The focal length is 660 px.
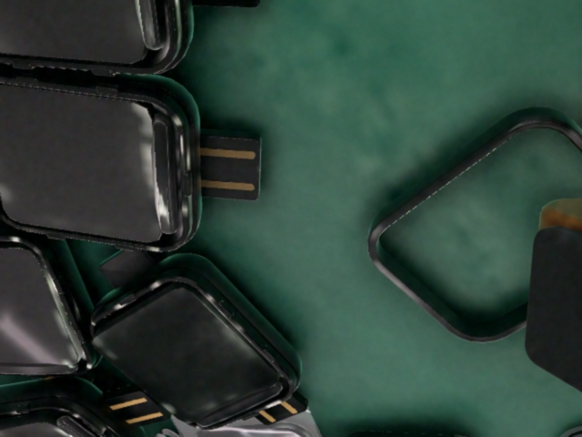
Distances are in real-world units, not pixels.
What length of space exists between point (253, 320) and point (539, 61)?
7.4 centimetres

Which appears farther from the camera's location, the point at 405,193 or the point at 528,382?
the point at 528,382

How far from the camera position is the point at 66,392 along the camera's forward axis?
151 mm

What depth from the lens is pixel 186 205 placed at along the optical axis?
12.0 centimetres

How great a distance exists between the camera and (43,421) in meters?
0.150

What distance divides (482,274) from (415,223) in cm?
1.8

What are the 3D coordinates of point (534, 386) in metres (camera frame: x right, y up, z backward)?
(0.053, -0.037, -0.144)

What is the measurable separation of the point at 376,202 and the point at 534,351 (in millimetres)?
40

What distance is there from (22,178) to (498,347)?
0.333ft

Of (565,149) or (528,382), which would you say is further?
(528,382)

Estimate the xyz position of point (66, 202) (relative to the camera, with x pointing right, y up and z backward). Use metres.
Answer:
(-0.042, 0.003, -0.125)

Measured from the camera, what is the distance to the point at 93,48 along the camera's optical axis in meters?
0.106

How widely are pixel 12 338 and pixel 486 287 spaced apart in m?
0.103

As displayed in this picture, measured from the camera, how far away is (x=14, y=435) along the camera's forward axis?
0.512 feet

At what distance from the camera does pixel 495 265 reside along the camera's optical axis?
0.421 ft

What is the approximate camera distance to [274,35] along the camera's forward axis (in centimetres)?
11.0

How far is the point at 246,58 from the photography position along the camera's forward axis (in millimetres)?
113

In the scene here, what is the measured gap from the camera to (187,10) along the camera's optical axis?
10.3cm

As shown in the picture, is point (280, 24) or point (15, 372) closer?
point (280, 24)

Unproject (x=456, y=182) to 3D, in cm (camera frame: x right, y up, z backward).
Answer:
(3.0, 0.7, -12.0)
